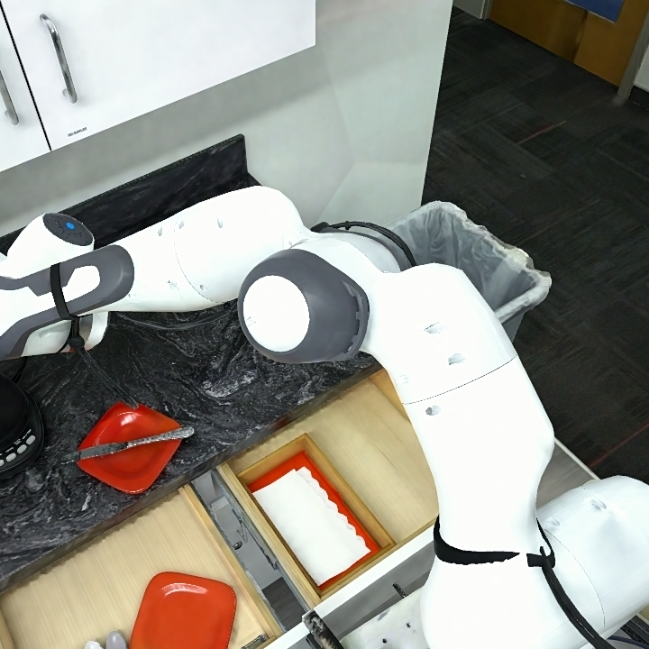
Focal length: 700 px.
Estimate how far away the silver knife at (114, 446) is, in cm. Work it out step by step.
Real size ≈ 22.7 cm
Endpoints: (59, 459), (193, 430)
Apparent size = √((193 - 59)² + (459 - 430)²) = 137 px
Depth = focal length · real size / apparent size = 700 · 22.7 / 137 = 116.0 cm
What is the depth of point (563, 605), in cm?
52.9
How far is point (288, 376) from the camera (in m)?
1.260
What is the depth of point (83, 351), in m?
0.886
